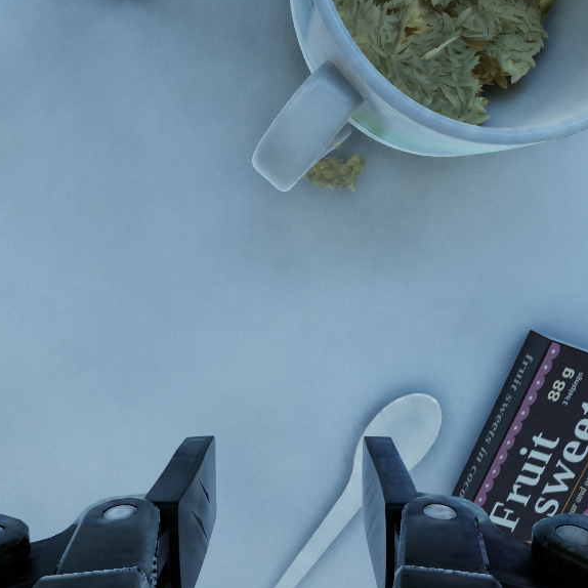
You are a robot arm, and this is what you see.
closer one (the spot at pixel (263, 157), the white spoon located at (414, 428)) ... the spot at pixel (263, 157)
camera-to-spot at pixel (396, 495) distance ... 8.8 cm
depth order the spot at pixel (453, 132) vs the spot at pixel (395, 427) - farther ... the spot at pixel (395, 427)
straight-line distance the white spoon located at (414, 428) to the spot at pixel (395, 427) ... 0.9 cm
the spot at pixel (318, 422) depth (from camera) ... 24.7 cm
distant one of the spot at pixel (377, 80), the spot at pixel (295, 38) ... the spot at pixel (295, 38)
